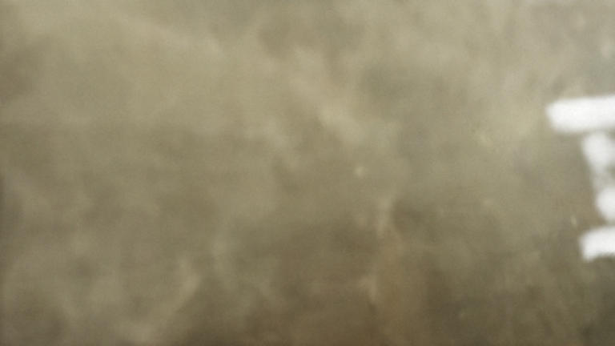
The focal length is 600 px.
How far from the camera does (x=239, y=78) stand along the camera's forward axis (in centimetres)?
11.5

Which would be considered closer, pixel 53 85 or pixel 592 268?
pixel 53 85

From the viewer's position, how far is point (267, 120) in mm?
115

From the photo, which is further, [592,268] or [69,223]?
[592,268]

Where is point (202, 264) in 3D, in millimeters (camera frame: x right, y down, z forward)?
(-18, 16, 104)

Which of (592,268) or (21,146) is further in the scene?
(592,268)

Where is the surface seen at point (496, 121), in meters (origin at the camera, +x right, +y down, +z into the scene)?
(0.042, -0.011, 0.132)

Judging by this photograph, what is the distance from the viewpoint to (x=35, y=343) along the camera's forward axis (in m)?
0.093

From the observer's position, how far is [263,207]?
0.362 ft

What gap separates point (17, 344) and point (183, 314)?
26 mm

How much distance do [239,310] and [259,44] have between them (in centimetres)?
5.1

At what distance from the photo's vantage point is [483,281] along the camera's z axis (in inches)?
4.81

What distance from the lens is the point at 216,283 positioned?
0.104m

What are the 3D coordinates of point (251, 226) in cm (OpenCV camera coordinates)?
(-1.0, 1.0, 10.9)

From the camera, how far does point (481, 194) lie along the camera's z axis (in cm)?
12.7

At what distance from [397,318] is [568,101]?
0.068 m

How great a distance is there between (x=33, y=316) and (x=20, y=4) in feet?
0.175

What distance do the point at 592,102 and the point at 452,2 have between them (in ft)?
0.138

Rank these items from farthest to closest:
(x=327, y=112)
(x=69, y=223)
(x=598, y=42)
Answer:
(x=598, y=42), (x=327, y=112), (x=69, y=223)

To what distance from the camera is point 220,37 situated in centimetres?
11.5

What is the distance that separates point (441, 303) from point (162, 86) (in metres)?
0.068

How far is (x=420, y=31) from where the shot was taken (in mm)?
131

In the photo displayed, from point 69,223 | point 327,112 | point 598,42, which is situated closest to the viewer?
point 69,223
